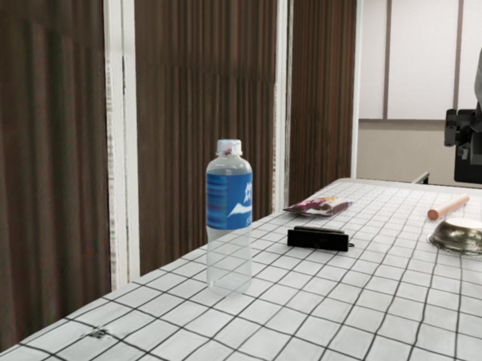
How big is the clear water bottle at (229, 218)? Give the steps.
Physical span ≈ 18.0 cm
Edge pixels: (229, 156), (229, 296)
Span in pixels = 296 - 156 = 140 px
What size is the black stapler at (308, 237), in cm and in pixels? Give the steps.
Physical span ≈ 10.9 cm
Edge pixels: (287, 235), (348, 241)
Span in pixels = sqrt((348 - 287)^2 + (241 - 235)^2) = 61 px
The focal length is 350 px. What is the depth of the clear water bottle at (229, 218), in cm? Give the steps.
Depth = focal length * physical span / span in pixels = 350 * 18.0 / 140 = 45.0 cm
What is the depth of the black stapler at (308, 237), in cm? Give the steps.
Depth = focal length * physical span / span in pixels = 350 * 10.9 / 61 = 62.5 cm
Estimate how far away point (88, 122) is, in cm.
49.3
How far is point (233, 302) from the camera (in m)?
0.448
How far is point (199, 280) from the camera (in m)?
0.506
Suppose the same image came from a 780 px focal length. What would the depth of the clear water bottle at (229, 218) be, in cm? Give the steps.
Depth = focal length * physical span / span in pixels = 780 * 18.0 / 140 = 100.3 cm
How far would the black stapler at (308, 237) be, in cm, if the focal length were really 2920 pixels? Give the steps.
Depth = focal length * physical span / span in pixels = 2920 * 10.9 / 61 = 521.8 cm
